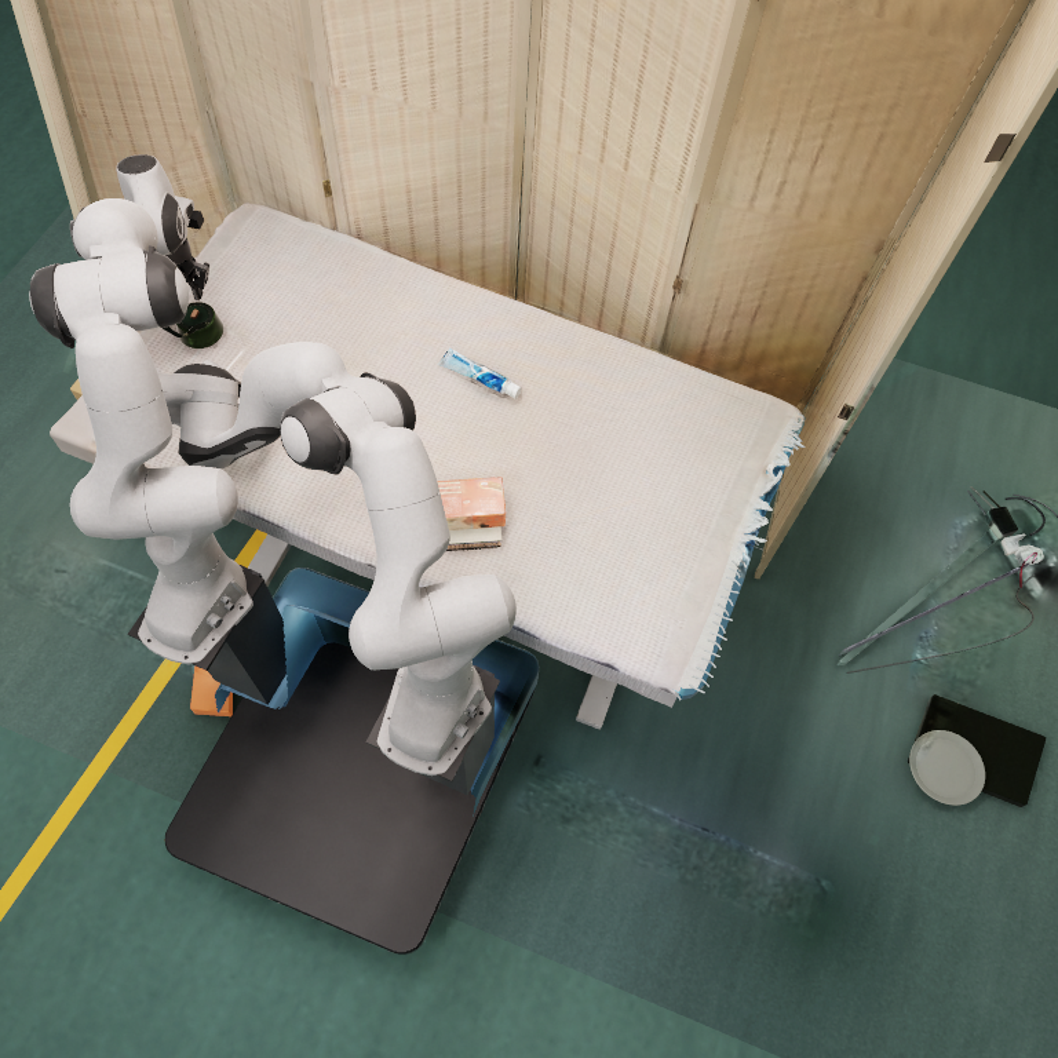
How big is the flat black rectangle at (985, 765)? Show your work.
Actual size ≈ 31.1 cm
Endpoints: (915, 740), (1033, 782)
Apparent size = √((1033 - 915)² + (782 - 740)²) = 125 px
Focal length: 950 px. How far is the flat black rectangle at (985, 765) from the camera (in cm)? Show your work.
Depth = focal length × actual size / apparent size = 950 × 31.1 / 125 = 236.4 cm
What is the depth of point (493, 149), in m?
2.115
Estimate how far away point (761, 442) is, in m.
2.038
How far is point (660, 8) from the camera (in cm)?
164.7
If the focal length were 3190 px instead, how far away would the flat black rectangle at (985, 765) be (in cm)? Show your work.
Depth = focal length × actual size / apparent size = 3190 × 31.1 / 125 = 793.7 cm
